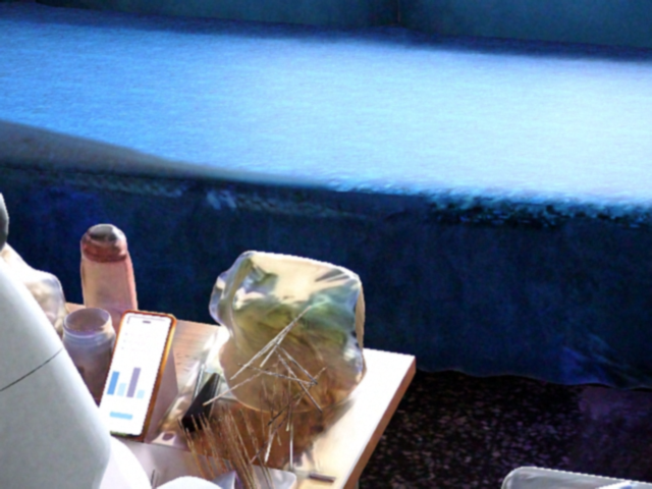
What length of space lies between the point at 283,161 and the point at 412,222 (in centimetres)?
26.5

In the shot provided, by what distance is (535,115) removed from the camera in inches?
106.52

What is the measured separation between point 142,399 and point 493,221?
0.802 metres

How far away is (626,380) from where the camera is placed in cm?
251.4

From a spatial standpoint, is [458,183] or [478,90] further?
[478,90]

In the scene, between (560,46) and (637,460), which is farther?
(560,46)

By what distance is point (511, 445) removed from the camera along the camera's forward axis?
2.544 meters

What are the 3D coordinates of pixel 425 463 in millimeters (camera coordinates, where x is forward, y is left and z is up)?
(2508, -172, -378)

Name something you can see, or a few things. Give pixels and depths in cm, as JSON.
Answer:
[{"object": "phone", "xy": [139, 391], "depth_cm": 187.1}]

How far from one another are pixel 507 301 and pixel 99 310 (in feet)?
2.698

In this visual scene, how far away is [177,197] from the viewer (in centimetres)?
253.5

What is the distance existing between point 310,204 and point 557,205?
0.420 metres

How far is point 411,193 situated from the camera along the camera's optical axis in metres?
2.448

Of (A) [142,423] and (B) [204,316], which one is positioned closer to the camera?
(A) [142,423]

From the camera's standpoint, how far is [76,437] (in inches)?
40.60

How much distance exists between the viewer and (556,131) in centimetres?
263.7

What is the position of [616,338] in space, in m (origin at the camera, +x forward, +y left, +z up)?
(2.483, -0.499, -0.162)

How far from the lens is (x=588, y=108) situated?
8.948 feet
